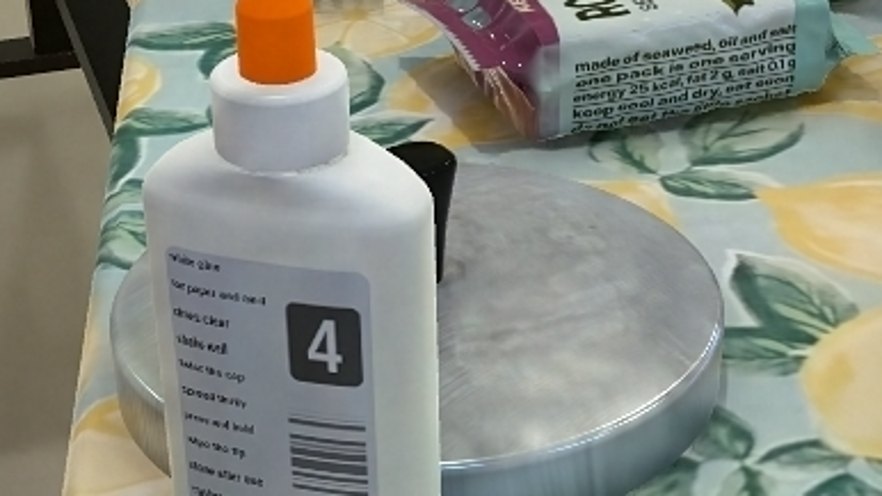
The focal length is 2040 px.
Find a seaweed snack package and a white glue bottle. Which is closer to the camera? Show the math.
Seaweed snack package: pixel (652, 51), depth ≈ 62.5 cm
White glue bottle: pixel (323, 273), depth ≈ 39.0 cm
Depths: 39.0 < 62.5
Closer: white glue bottle
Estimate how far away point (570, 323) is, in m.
0.493
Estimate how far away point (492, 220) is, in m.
0.540
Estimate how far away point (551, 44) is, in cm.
61.5
